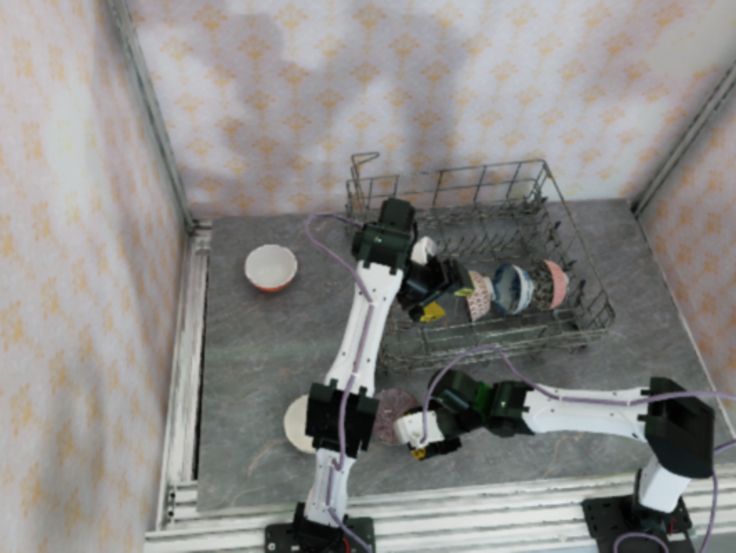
What depth does the camera see the bowl at (272,266) at? Roughly is fine.

135 centimeters

How far from the camera would you say pixel (62,165) is? Roughly is fine.

75 centimeters

What distance separates pixel (181,480) from the camera? Roughly is fine.

115 centimeters

How far off is the bowl at (272,266) from pixel (648,418)? Roughly is fine.

86 centimeters

For this photo, is pixel (481,414) or the grey wire dish rack at (530,208) closer to the camera?

Pixel (481,414)

Distance of pixel (65,28) from the lens? Roughly is fine.

78 centimeters

How far away does pixel (340,397) sit from the point where this was shot? Roughly is fine.

75 centimeters

